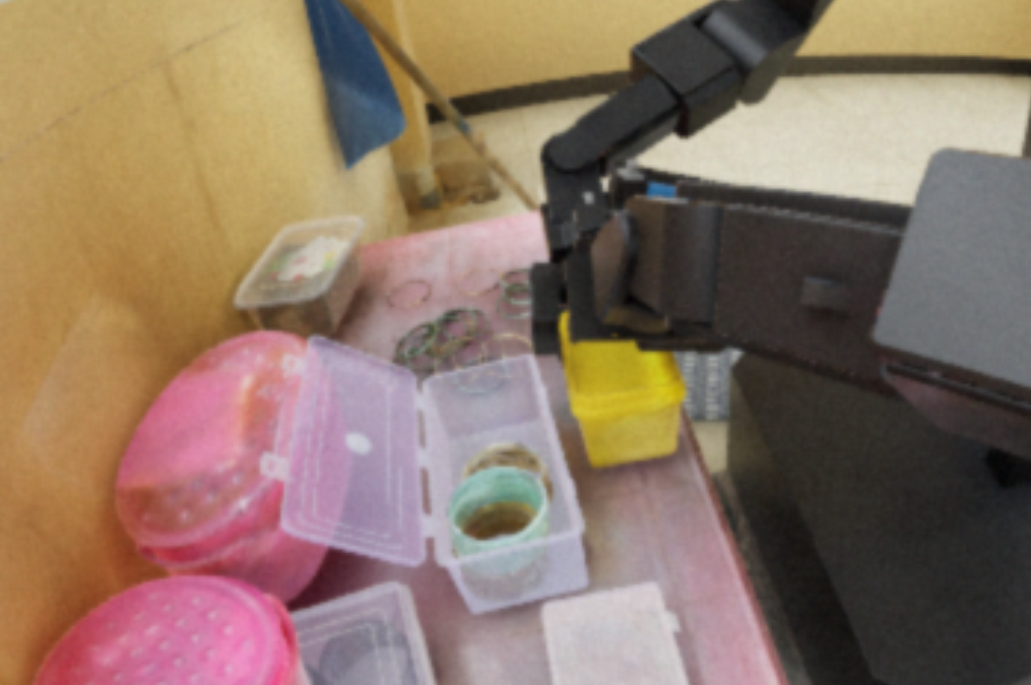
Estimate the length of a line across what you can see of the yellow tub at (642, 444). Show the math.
Real size ~ 7.5 cm
Edges: (585, 444), (678, 430)
Size in the image = sqrt((678 - 585)**2 + (444 - 430)**2) = 94 px
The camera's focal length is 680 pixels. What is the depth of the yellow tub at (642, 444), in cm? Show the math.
Distance = focal length * real size / size in the image = 680 * 7.5 / 94 = 54.3 cm
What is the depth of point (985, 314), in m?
0.184
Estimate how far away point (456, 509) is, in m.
0.458
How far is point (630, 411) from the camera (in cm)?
51.4
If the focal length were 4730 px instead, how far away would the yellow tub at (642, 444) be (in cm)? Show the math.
Distance = focal length * real size / size in the image = 4730 * 7.5 / 94 = 377.4 cm
